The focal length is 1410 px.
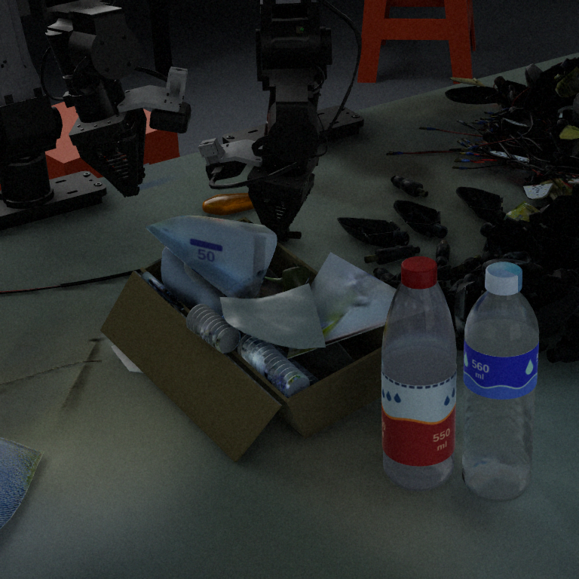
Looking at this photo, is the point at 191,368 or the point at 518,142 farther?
the point at 518,142

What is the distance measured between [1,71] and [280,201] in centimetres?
37.6

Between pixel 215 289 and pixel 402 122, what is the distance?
699 millimetres

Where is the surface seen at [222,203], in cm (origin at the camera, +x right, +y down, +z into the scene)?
(-8.6, -11.1, 181.4)

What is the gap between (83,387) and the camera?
1469mm

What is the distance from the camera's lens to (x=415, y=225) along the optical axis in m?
1.726

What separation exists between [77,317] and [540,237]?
1.802 feet

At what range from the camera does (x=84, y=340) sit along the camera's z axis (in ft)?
5.092

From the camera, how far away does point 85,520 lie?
127.4 centimetres

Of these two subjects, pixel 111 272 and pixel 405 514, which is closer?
pixel 405 514

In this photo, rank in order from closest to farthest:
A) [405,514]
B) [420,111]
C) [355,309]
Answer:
[405,514] → [355,309] → [420,111]

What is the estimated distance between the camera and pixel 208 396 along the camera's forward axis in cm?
138.2

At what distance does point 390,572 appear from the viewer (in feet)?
3.922

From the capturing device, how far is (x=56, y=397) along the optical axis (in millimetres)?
1454

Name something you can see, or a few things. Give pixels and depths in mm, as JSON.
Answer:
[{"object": "thin grey sheet", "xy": [295, 318], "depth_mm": 1352}, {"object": "clear water bottle", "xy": [497, 341], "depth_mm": 1183}]

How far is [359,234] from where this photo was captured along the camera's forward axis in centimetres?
171.6

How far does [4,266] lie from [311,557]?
668mm

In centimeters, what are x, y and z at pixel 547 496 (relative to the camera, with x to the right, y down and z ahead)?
(23.3, 18.7, 127.7)
